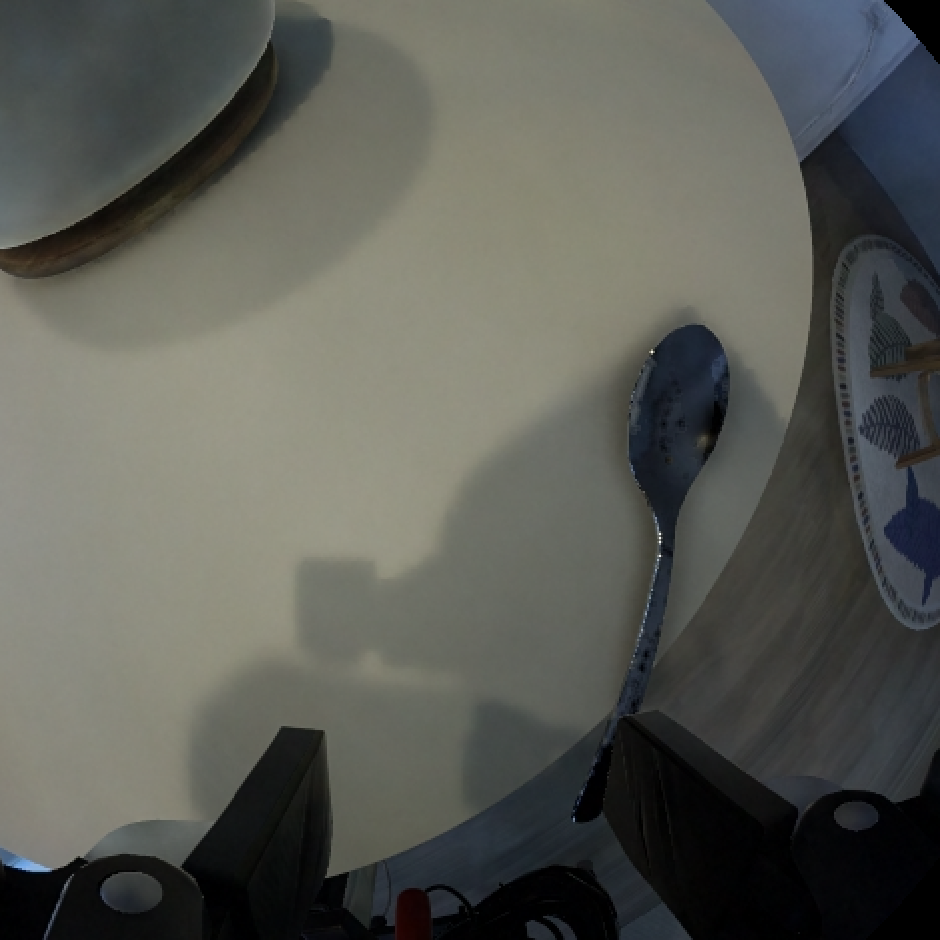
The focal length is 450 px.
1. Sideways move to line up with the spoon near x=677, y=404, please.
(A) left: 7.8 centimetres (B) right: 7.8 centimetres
(B)
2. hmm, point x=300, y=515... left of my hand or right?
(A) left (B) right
(A)
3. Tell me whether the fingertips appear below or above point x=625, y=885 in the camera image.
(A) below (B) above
(B)
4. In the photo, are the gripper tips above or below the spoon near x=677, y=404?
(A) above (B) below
(B)
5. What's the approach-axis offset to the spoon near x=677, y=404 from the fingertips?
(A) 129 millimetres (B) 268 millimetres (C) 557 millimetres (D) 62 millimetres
(D)
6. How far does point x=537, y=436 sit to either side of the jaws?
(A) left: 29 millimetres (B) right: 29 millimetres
(B)
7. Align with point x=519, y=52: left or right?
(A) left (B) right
(B)
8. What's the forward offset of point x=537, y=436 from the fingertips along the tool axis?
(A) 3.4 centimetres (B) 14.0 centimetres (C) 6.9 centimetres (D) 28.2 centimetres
(C)
